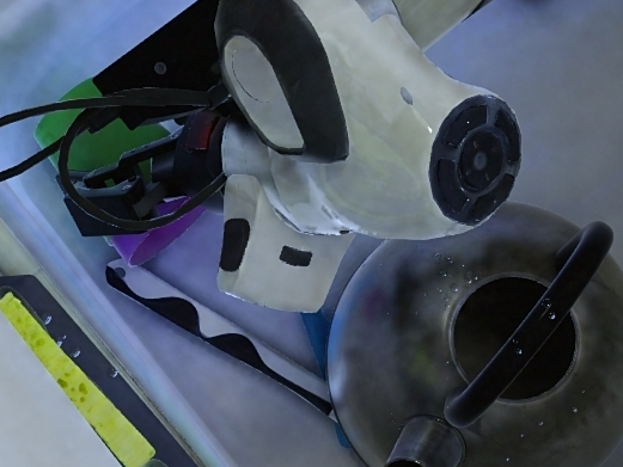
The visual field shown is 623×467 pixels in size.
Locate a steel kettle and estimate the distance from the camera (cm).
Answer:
[511, 417], 191.2 cm

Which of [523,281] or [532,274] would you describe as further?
[523,281]

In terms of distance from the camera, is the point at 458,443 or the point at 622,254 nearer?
the point at 458,443

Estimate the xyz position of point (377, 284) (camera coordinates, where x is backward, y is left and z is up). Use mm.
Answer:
(-1948, -39, -30)

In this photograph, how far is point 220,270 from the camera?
6.032 ft

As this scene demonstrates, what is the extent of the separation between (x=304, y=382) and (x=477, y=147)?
1.138 feet

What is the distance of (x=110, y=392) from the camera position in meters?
1.841

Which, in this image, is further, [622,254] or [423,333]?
[622,254]

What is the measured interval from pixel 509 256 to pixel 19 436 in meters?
0.737

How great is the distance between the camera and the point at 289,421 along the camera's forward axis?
2.038 meters

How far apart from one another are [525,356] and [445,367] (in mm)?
102

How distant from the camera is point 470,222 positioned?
5.701 ft

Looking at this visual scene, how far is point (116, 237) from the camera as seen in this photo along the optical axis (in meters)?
1.990

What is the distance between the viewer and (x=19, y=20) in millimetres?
1906

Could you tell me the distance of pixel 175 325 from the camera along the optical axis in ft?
6.691

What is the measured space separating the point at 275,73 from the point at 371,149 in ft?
0.215

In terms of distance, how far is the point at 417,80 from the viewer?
171.5 cm

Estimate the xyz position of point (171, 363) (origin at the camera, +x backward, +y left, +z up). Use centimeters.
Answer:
(-202.9, 8.6, -8.0)
